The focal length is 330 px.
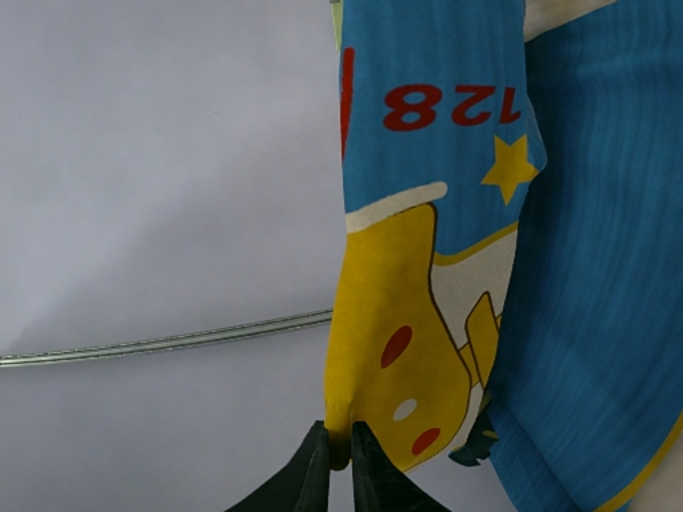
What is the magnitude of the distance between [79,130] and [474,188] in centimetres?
52.1

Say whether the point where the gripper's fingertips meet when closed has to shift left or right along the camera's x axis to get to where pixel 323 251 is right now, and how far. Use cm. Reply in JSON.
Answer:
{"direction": "left", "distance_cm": 2.8}

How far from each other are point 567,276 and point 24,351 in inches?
34.94

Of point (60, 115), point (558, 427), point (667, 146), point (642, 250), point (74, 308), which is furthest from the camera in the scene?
point (74, 308)

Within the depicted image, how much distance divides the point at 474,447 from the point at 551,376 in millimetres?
80

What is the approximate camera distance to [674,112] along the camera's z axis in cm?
7.5

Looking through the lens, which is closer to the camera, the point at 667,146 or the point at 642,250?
the point at 667,146

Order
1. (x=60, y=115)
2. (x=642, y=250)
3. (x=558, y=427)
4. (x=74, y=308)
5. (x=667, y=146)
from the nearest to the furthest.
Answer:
(x=667, y=146), (x=642, y=250), (x=558, y=427), (x=60, y=115), (x=74, y=308)

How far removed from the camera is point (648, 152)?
0.307 feet

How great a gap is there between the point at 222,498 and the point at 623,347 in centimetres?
37.1

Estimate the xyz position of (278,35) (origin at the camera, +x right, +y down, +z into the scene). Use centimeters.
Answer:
(-8.6, -29.9, 36.7)

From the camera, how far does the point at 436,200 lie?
0.10 m

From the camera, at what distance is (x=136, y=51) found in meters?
0.33

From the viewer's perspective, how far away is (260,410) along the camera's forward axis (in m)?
0.38

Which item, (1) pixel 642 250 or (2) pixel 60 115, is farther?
(2) pixel 60 115

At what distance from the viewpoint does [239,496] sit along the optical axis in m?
0.26

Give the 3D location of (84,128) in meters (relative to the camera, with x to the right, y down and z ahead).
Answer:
(-0.377, -0.187, 0.349)

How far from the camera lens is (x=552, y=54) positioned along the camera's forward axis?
132 millimetres

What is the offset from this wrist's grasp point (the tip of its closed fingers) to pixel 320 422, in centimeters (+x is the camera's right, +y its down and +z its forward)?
(-0.7, 0.1, 0.0)

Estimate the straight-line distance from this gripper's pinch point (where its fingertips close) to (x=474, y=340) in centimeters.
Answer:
8.0

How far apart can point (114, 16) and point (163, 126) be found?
197 mm

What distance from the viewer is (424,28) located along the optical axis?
0.08 meters

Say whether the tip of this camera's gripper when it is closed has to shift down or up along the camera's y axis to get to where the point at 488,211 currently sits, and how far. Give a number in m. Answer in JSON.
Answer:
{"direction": "up", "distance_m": 0.074}

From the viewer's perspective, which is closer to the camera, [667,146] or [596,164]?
[667,146]

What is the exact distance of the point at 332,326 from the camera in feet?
0.34

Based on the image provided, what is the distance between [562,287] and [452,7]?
169mm

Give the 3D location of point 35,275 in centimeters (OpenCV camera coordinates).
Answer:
(-55.2, 3.5, 40.4)
